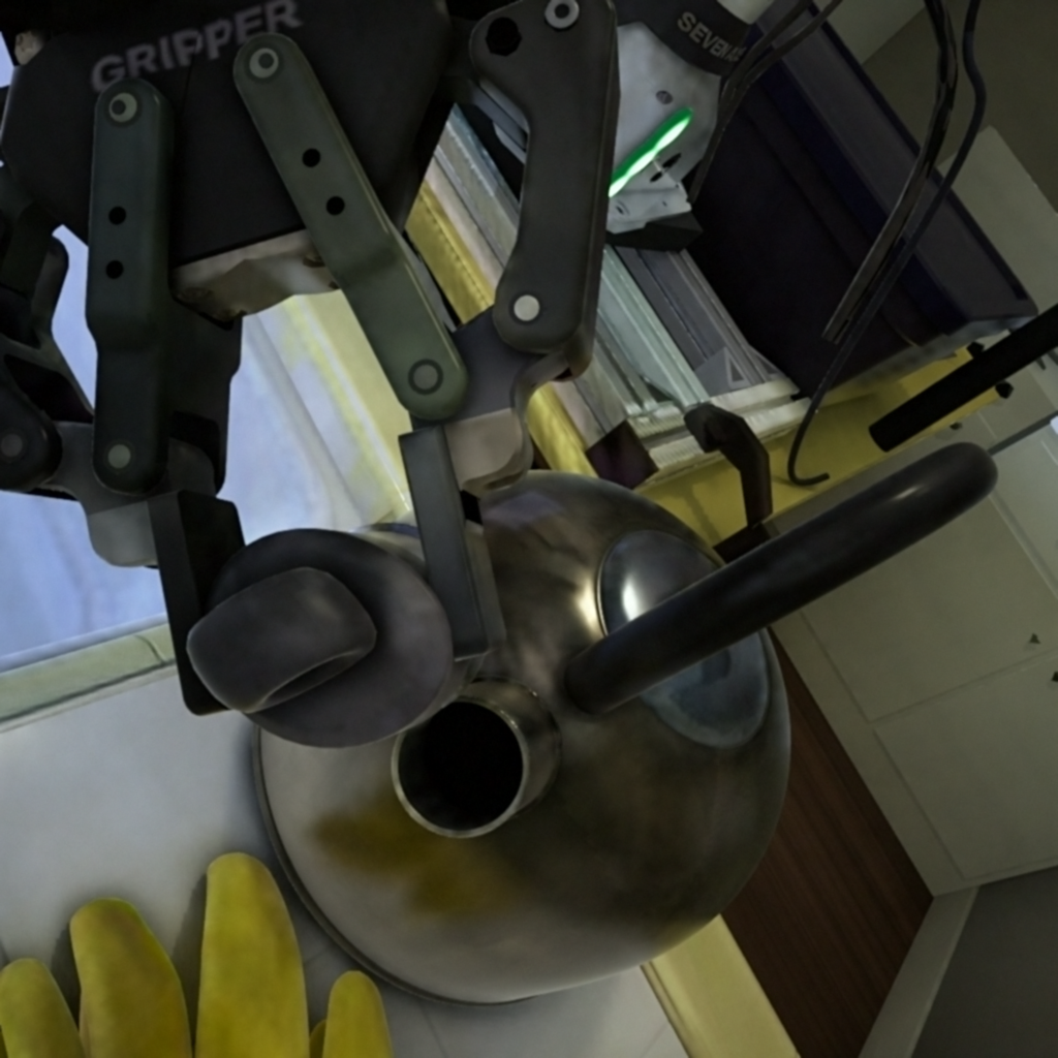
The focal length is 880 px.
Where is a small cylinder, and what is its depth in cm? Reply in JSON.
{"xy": [354, 614], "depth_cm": 12.7}
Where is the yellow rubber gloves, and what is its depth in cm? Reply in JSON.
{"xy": [255, 938], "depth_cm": 25.8}
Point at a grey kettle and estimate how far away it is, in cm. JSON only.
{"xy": [470, 875], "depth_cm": 25.8}
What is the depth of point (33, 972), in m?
0.228
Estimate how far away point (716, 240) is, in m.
0.770
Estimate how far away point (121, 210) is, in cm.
14.4
